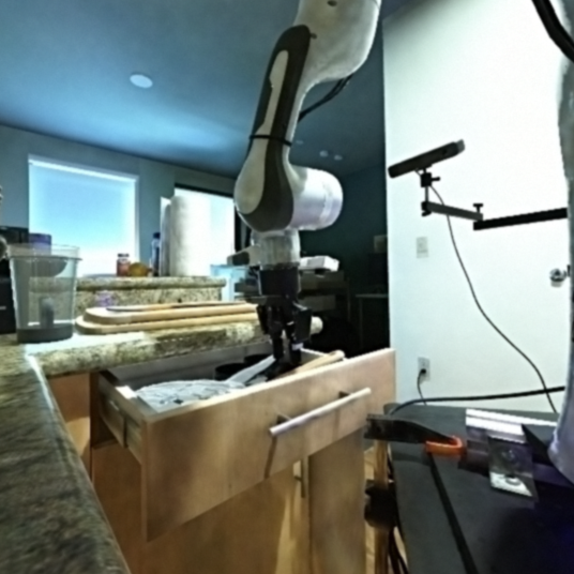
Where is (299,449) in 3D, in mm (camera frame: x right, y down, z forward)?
(18, 226, 455)

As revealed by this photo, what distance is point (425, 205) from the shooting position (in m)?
0.686

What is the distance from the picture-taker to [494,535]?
0.248 metres

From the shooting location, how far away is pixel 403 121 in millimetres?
1836

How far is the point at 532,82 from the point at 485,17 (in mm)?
448

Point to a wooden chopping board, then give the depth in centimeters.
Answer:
(81, 325), 61.9 centimeters

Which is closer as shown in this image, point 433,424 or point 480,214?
point 433,424

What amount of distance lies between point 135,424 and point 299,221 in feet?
1.144

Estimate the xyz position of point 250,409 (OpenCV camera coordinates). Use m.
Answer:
(-0.045, 0.150, 0.398)

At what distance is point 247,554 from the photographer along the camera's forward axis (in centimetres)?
69.9

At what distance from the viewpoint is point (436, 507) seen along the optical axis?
0.981ft

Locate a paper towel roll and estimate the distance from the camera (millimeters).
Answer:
[189,244], 1069 millimeters

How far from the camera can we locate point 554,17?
195 millimetres

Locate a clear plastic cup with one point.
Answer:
[53, 267]

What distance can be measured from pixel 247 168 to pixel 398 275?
1.648 m

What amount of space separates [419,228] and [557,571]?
1.755 metres

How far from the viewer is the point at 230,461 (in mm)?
381

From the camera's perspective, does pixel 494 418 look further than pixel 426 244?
No

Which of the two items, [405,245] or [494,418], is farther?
[405,245]

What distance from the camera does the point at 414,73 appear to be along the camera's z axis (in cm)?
177.2
